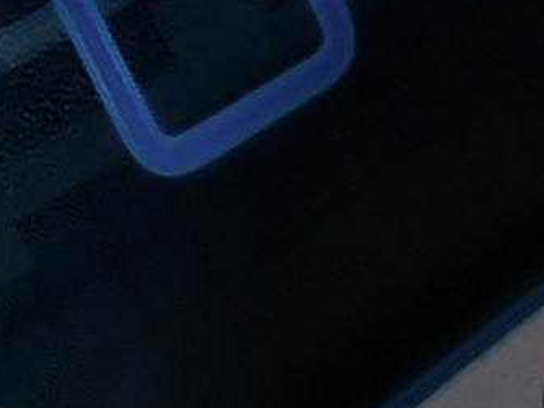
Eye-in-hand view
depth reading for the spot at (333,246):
0.702 meters
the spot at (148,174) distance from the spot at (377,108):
0.126 meters
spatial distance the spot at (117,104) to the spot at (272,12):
0.089 meters
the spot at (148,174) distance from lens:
0.653 meters
